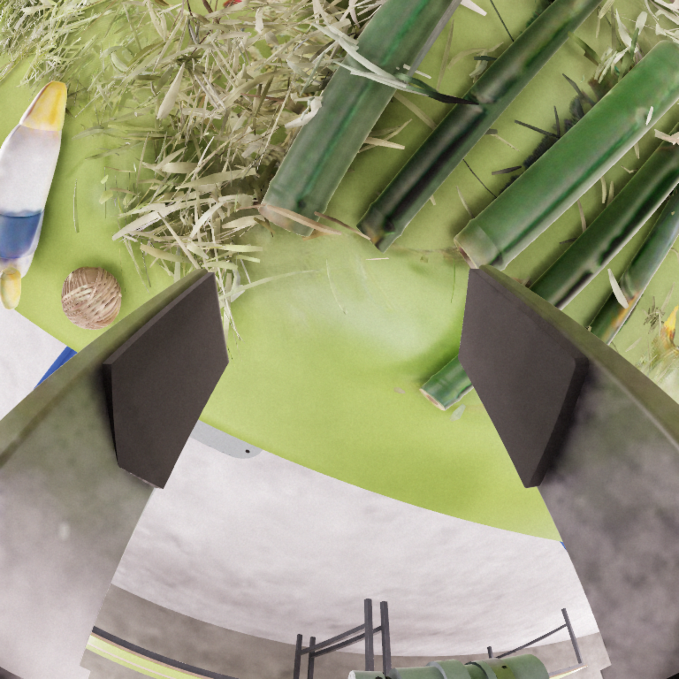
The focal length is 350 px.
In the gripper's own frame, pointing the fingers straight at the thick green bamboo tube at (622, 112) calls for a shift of 16.3 centimeters right and 10.0 centimeters up.
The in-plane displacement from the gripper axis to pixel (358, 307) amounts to 0.9 centimeters right and 4.2 centimeters down.
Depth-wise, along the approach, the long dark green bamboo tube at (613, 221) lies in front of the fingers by 9.4 centimeters.
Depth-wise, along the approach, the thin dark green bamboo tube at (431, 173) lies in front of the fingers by 9.5 centimeters.
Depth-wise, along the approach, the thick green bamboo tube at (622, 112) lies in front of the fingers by 8.3 centimeters.
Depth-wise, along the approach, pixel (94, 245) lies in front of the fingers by 11.8 centimeters.
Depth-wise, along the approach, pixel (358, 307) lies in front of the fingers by 11.6 centimeters.
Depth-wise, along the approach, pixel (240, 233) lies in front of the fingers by 11.7 centimeters.
